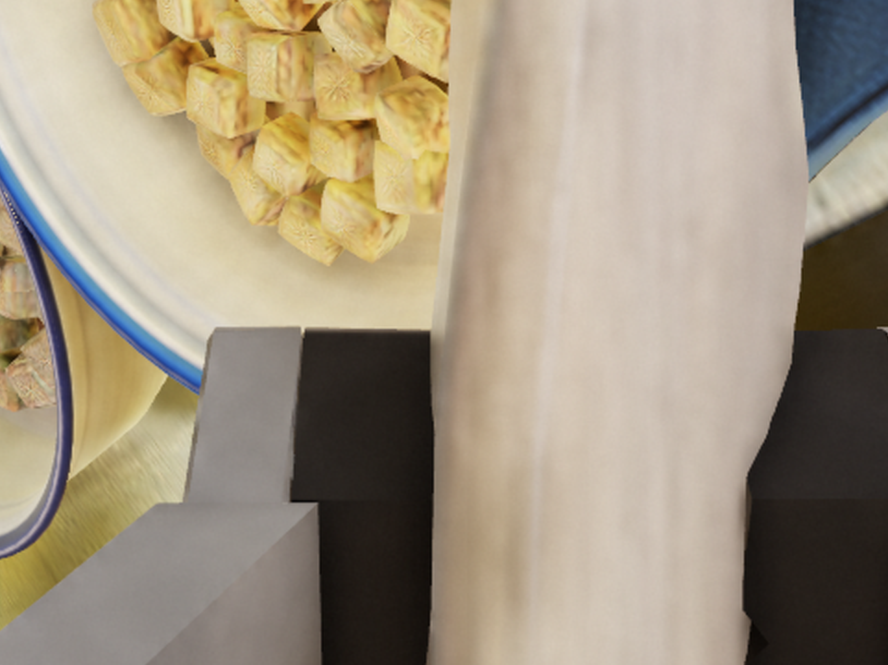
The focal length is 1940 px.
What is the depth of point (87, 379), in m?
0.488
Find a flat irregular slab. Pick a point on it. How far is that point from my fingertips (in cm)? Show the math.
Where the fingertips would meet: at (579, 414), depth ~ 11.1 cm
Flat irregular slab: at (600, 477), depth ~ 8.0 cm
Ahead = object depth - fingertip depth = 8.0 - 11.1 = -3.1 cm
Right of the fingertips ~ -0.2 cm
Down from the fingertips ~ -0.3 cm
Distance = sqrt(ahead**2 + right**2 + down**2) = sqrt((-3.1)**2 + (-0.2)**2 + (-0.3)**2) = 3.1 cm
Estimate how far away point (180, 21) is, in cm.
42.6
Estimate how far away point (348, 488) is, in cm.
9.1
